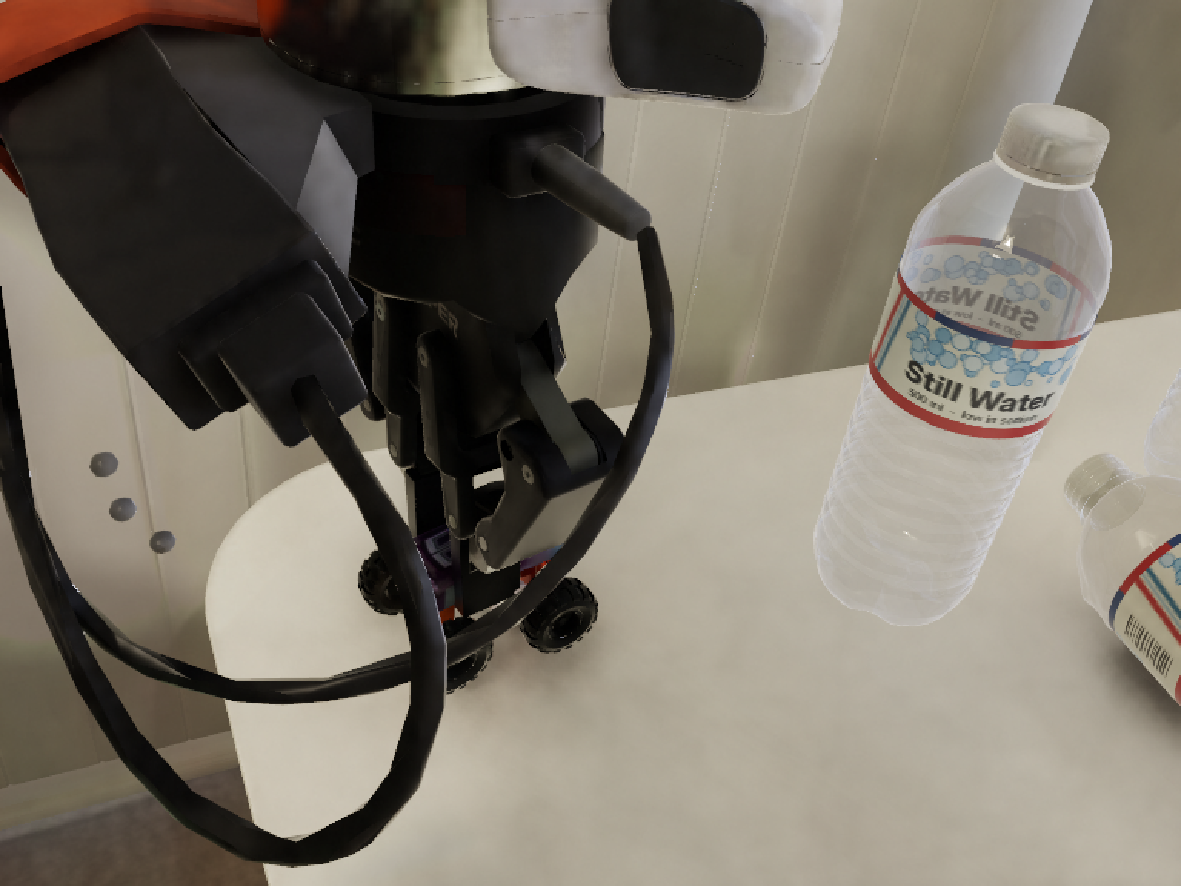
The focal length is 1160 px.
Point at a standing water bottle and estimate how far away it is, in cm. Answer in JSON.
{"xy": [986, 385], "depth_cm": 36.6}
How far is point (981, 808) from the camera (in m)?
0.385
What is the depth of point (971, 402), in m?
0.371
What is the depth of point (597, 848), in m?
0.358
